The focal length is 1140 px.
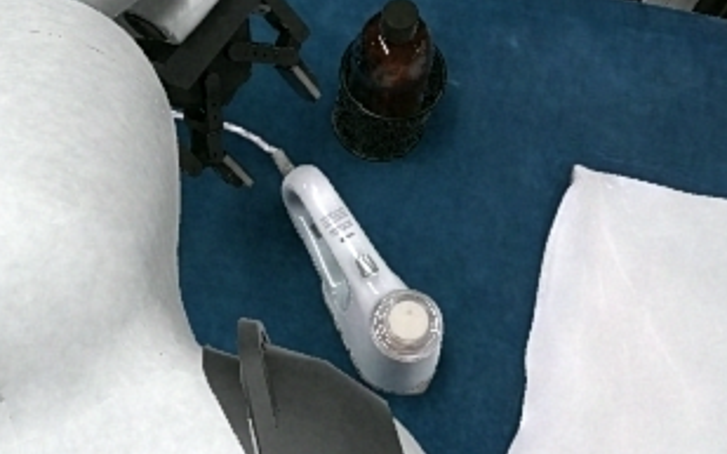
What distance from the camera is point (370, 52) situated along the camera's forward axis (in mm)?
902

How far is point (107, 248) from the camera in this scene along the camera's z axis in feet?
1.010

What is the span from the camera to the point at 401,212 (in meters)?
1.031

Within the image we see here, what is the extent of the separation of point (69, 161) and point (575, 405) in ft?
2.390

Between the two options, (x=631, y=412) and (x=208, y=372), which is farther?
(x=631, y=412)

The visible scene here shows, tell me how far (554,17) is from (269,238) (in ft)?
1.133

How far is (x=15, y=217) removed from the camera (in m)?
0.295

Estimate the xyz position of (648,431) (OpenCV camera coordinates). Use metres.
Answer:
(0.228, 0.165, 0.977)

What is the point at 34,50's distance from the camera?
35.4 centimetres

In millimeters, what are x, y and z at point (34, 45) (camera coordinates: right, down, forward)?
(-106, -58, 357)

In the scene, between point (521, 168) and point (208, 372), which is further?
point (521, 168)

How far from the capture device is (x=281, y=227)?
3.341 ft

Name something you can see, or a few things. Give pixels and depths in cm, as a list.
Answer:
- white handheld steamer (356, 276): 92.2 cm
- black mesh pen holder (342, 135): 103.4 cm

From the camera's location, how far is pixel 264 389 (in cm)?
30.8

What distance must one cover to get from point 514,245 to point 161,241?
0.718 meters

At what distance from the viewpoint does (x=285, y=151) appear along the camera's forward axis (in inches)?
40.97

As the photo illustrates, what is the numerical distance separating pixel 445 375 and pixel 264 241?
7.59 inches

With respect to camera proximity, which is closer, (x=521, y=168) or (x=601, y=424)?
(x=601, y=424)
